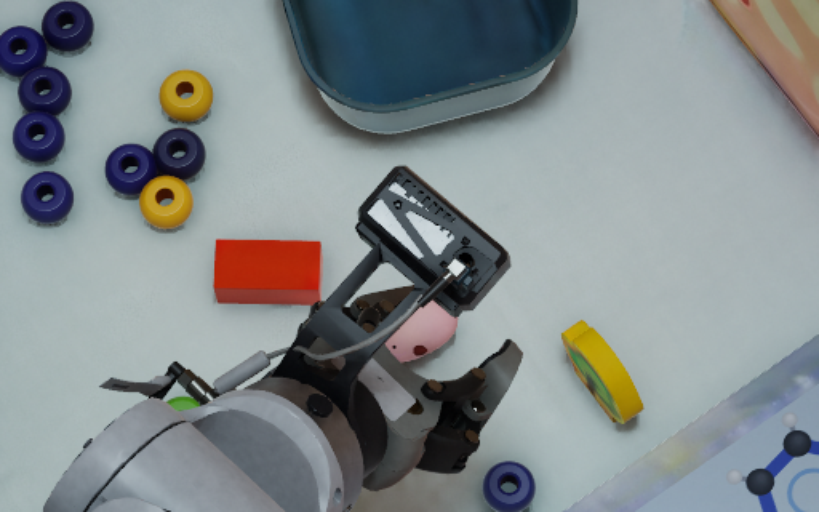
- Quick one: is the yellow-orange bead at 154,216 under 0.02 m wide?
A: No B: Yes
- A: No
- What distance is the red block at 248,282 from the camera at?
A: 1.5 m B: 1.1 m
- A: 1.5 m
